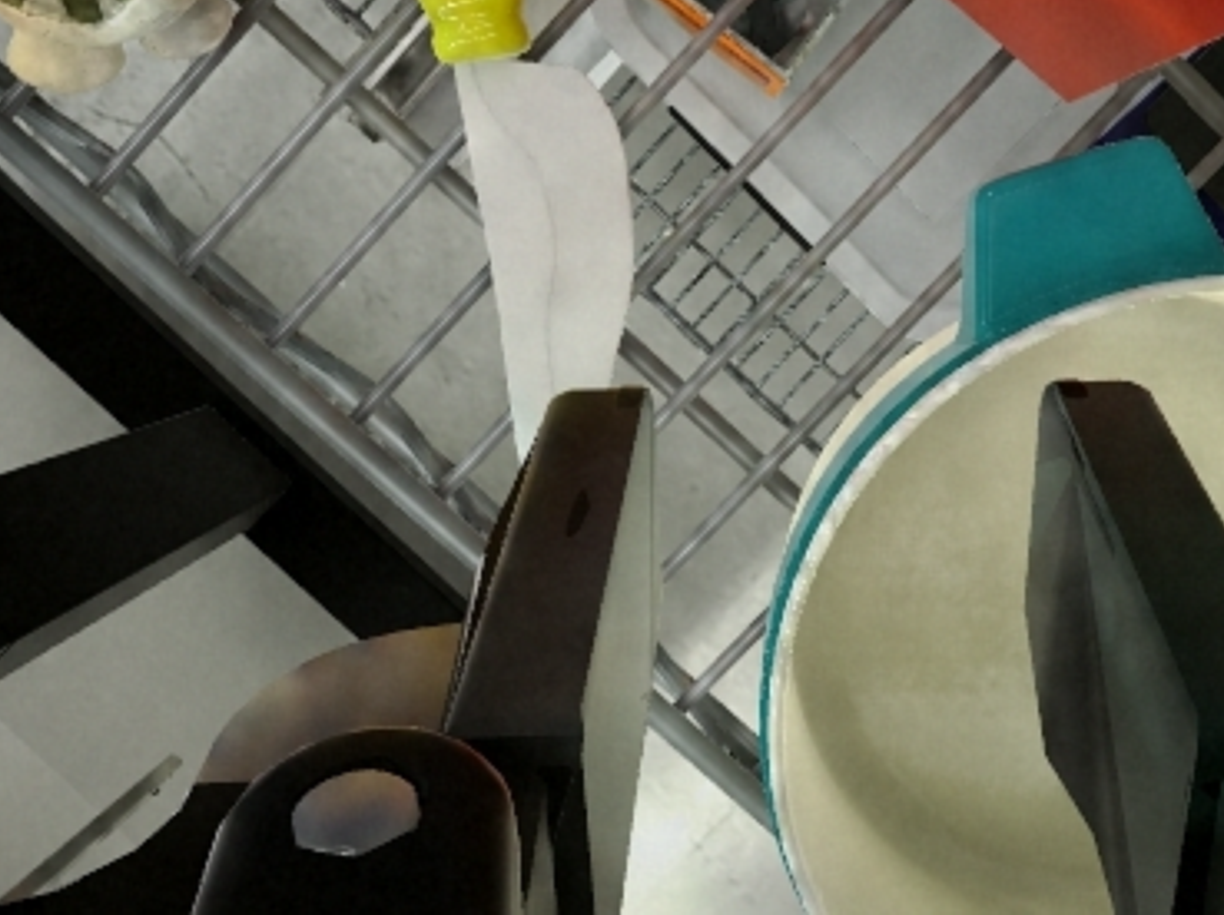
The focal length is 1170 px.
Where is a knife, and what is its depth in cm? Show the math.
Pixel: (548, 157)
Endpoints: (470, 152), (612, 116)
Apparent size = sqrt((612 - 470)^2 + (152 - 116)^2) = 146 px
Real size: about 2.5 cm
Depth = focal length * real size / apparent size = 1170 * 2.5 / 146 = 20.0 cm
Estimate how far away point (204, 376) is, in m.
0.840
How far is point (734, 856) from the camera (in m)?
0.998
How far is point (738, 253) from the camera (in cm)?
93.4
